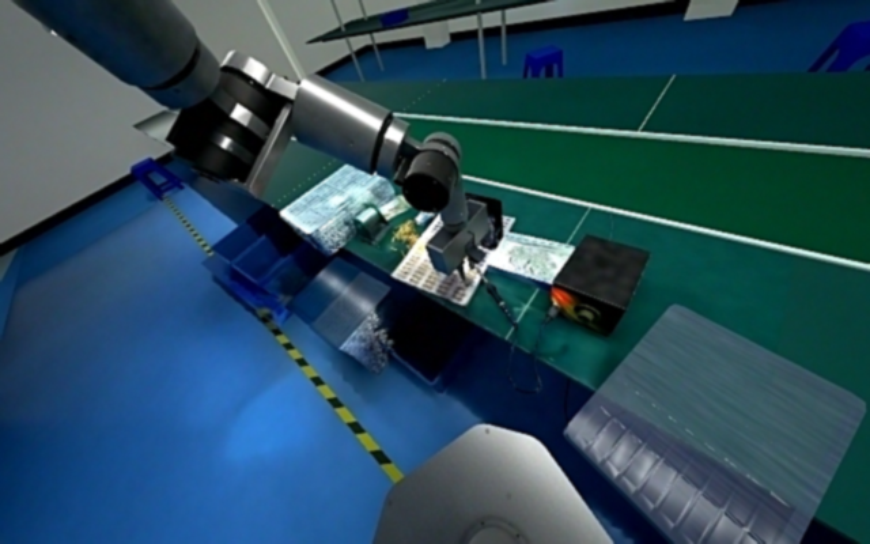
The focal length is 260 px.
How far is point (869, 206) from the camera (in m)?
0.56
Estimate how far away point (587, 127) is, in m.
0.98
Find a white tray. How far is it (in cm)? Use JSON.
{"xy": [559, 255], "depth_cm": 66.1}
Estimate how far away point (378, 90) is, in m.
1.91
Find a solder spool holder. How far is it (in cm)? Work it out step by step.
Position in the image: (379, 225)
Edge pixels: (356, 233), (391, 228)
Apparent size = √((391 - 356)² + (233 - 228)²) = 35 px
Real size ≈ 11.9 cm
Distance from the camera = focal length × real size / apparent size = 260 × 11.9 / 35 = 88.4 cm
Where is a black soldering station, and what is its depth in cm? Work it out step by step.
Position in the image: (602, 265)
Edge pixels: (585, 327), (608, 240)
Apparent size = √((608 - 585)² + (327 - 240)²) = 90 px
Real size ≈ 18.5 cm
Distance from the camera = focal length × real size / apparent size = 260 × 18.5 / 90 = 53.4 cm
